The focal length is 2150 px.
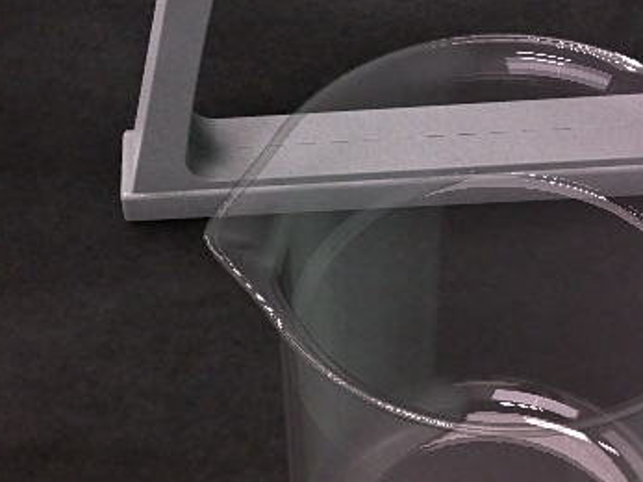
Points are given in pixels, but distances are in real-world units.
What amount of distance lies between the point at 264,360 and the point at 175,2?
8.9 centimetres

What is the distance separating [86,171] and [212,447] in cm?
9.4

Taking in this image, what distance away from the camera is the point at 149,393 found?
506 mm

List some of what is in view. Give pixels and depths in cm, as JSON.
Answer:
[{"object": "large glass beaker", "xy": [595, 273], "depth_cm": 42.1}]

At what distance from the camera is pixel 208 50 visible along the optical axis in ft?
1.897

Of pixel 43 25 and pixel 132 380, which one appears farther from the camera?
pixel 43 25

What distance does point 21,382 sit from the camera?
509 mm

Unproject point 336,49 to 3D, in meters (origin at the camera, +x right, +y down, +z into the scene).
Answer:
(0.004, -0.051, 0.577)

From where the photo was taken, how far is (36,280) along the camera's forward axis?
529mm

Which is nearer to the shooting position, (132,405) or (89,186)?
(132,405)

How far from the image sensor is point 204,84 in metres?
0.570

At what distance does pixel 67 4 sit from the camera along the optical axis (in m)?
0.592

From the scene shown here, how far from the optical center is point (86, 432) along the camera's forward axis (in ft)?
1.639

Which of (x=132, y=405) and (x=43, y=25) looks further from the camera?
(x=43, y=25)

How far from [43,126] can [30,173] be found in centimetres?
1.6

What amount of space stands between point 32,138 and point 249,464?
119mm

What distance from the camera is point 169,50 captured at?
0.494 metres

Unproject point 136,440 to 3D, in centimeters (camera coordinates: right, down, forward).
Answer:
(-4.3, 4.6, 49.8)
